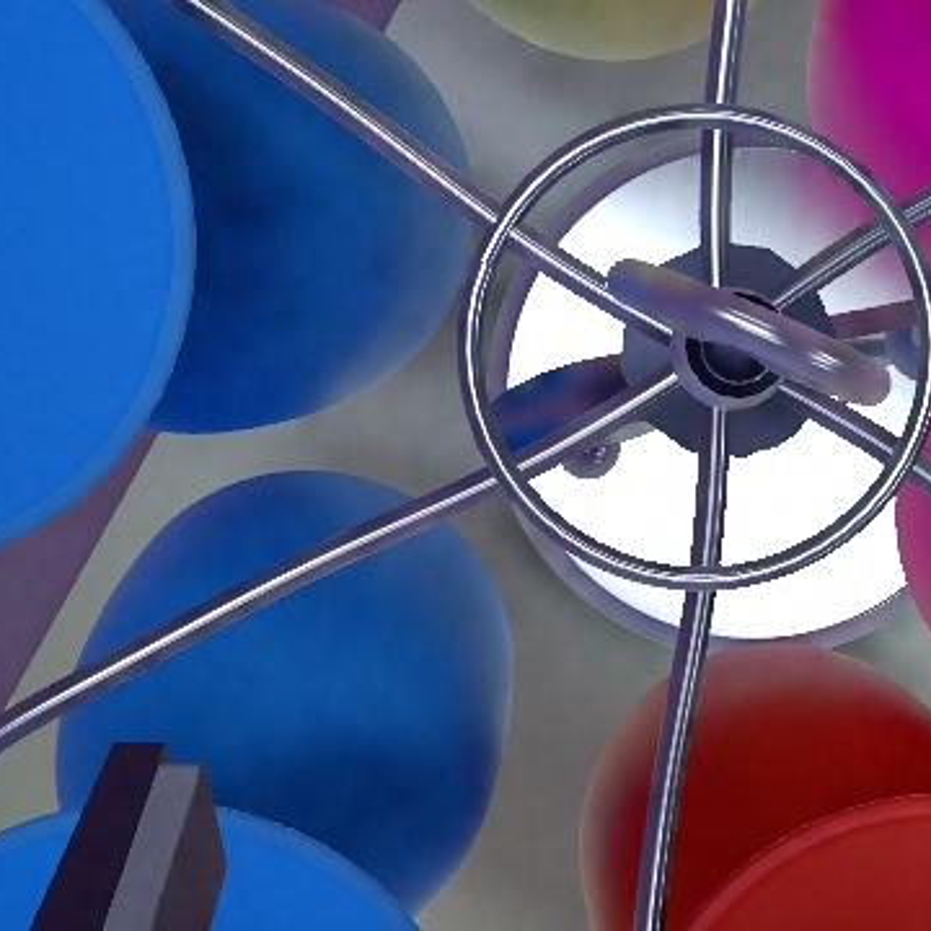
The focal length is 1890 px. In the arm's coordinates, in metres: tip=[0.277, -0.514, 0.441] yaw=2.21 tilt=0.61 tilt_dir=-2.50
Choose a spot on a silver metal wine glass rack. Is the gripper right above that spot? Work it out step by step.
Silver metal wine glass rack: at (761, 329)
Going straight down, the gripper lands at: (740, 528)
Gap right in the picture ≈ 0.000 m
Gap up in the picture ≈ 0.036 m
Picture right, in the arm's axes = (cos(yaw), sin(yaw)) = (cos(2.21), sin(2.21)) = (-0.597, 0.803)
Picture up, in the arm's axes = (-sin(yaw), cos(yaw)) = (-0.803, -0.597)
Move = gap right × picture right + gap up × picture up = 0.000 × (-0.597, 0.803) + 0.036 × (-0.803, -0.597) = (-0.029, -0.021) m
Goal = tip + move = (0.277, -0.514) + (-0.029, -0.021) = (0.248, -0.535) m
Distance to move = √((-0.029)² + (-0.021)²) = 0.036 m
Lined up (within 0.02 m)? 0.036 ≥ 0.02, so no
